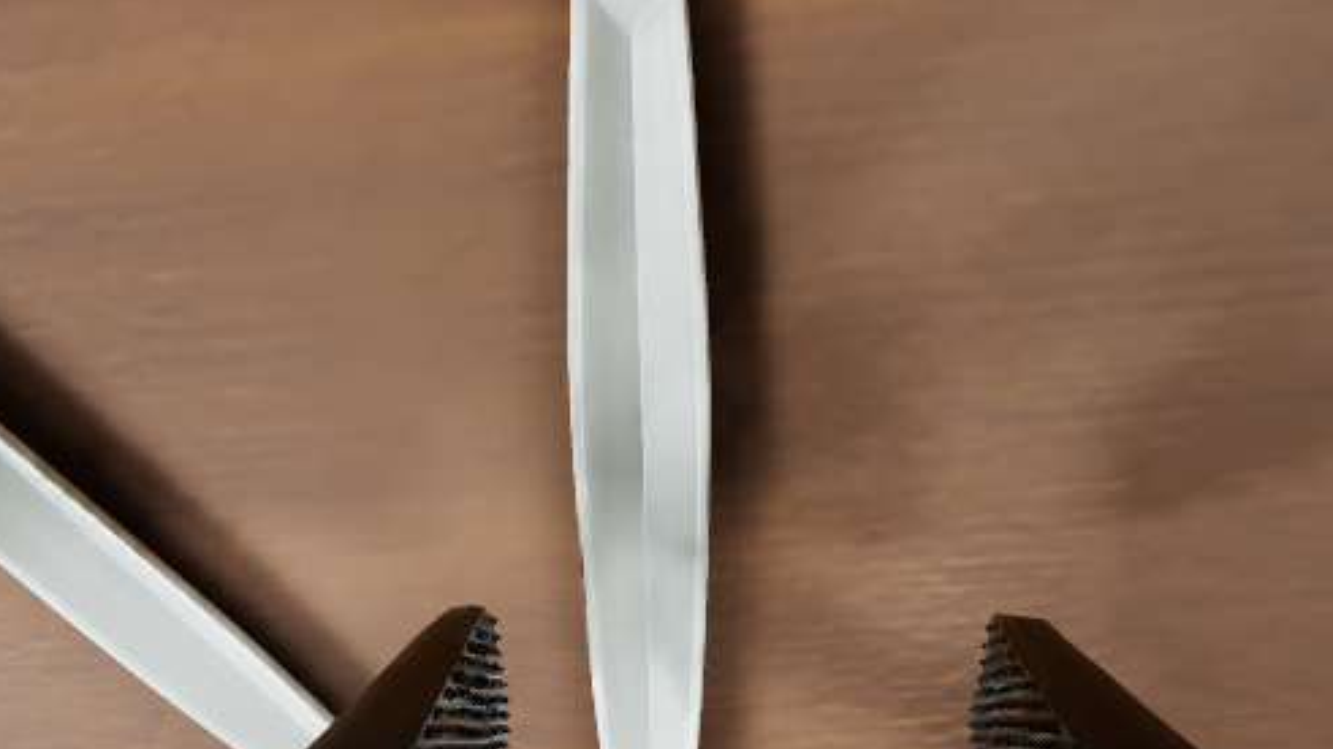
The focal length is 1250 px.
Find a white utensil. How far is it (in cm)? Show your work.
Position in the image: (625, 590)
Opposite edges: (576, 480), (711, 480)
Span in pixels = 711 - 576 = 135 px
Physical span: about 1.1 cm
Depth = focal length * physical span / span in pixels = 1250 * 1.1 / 135 = 10.2 cm
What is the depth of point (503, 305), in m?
0.100
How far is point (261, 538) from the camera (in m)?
0.114
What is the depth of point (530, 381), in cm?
10.5
